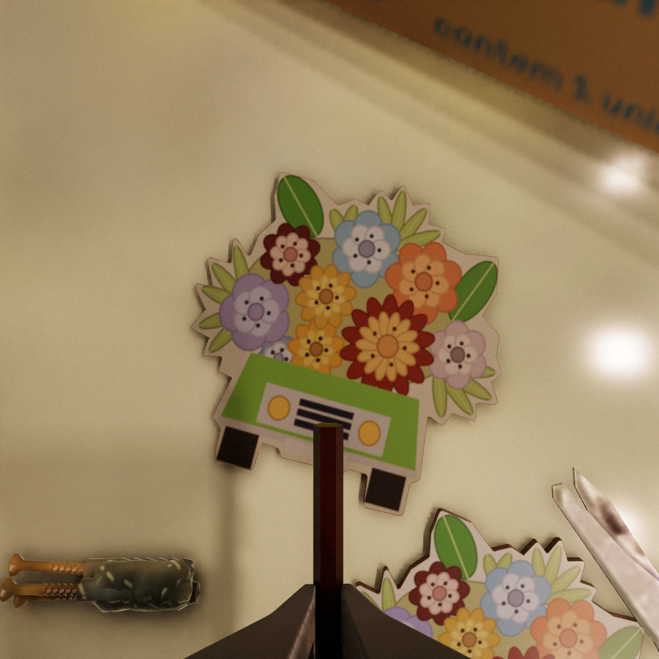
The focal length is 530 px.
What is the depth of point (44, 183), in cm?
19.2
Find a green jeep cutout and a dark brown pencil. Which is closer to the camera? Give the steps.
Green jeep cutout: at (384, 341), depth ≈ 18.8 cm
Dark brown pencil: at (330, 605), depth ≈ 13.0 cm
Compare the depths: 13.0 < 18.8
Closer to the camera: dark brown pencil
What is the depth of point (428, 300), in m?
0.188
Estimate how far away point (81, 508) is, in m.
0.192
